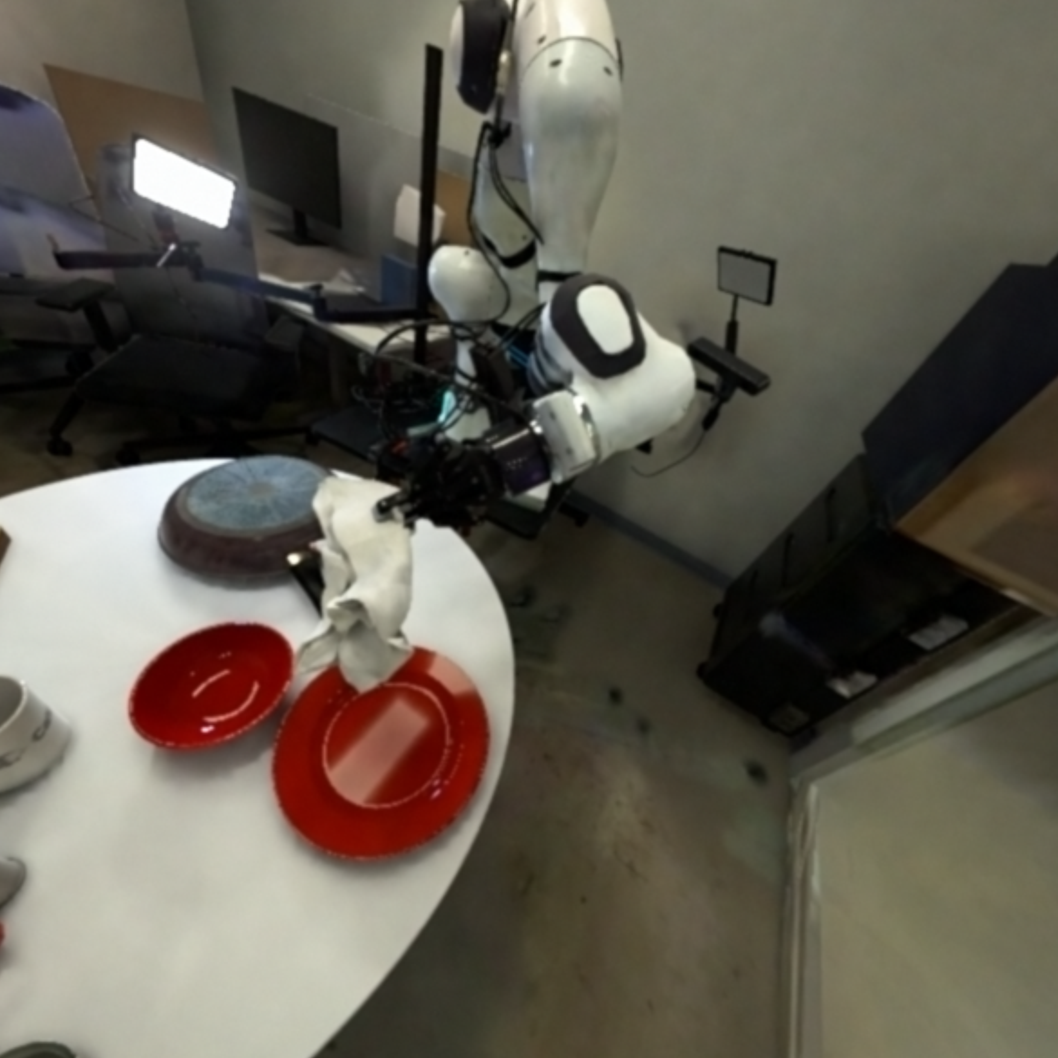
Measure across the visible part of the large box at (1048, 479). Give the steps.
Physical size ≈ 77.5 cm
Edge pixels: (1048, 265), (1048, 614)
Size in the image = 614 − 265 = 349 px
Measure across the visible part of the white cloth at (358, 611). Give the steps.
Physical size ≈ 20.0 cm
Edge pixels: (349, 683), (375, 481)
Size in the image = √((375 − 349)² + (683 − 481)²) = 204 px
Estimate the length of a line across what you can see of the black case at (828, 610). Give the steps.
Physical size ≈ 59.9 cm
Edge pixels: (765, 548), (896, 676)
Size in the image = √((896 − 765)² + (676 − 548)²) = 183 px
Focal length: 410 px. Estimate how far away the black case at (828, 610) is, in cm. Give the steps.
Depth = focal length × physical size ÷ size in the image = 410 × 59.9 ÷ 183 = 134.2 cm
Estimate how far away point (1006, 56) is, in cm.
100.2
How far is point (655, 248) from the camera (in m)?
1.532
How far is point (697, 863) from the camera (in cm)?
119.8
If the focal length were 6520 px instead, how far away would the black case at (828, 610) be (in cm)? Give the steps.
Depth = focal length × physical size ÷ size in the image = 6520 × 59.9 ÷ 183 = 2134.1 cm
